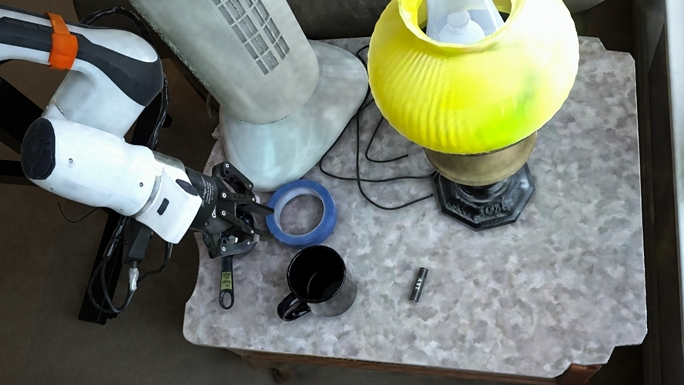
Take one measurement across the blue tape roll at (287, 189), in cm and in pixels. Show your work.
Physical size ≈ 10.6 cm
Edges: (276, 239), (326, 189)
Size in the image = √((326 − 276)² + (239 − 189)²) = 71 px
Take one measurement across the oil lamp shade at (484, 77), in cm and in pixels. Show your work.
Physical size ≈ 19.3 cm
Edges: (368, 77), (575, 77)
Size in the image = 575 − 368 = 207 px
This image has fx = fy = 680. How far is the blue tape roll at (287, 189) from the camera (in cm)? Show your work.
Depth = focal length × physical size / size in the image = 680 × 10.6 / 71 = 101.5 cm
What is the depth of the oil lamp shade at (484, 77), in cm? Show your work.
Depth = focal length × physical size / size in the image = 680 × 19.3 / 207 = 63.4 cm
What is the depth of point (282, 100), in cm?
99.9
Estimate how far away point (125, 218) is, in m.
0.881
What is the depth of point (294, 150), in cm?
106.2
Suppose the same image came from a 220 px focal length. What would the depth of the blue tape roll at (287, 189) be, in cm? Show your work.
Depth = focal length × physical size / size in the image = 220 × 10.6 / 71 = 32.8 cm
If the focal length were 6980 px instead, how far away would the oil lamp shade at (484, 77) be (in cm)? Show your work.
Depth = focal length × physical size / size in the image = 6980 × 19.3 / 207 = 650.8 cm
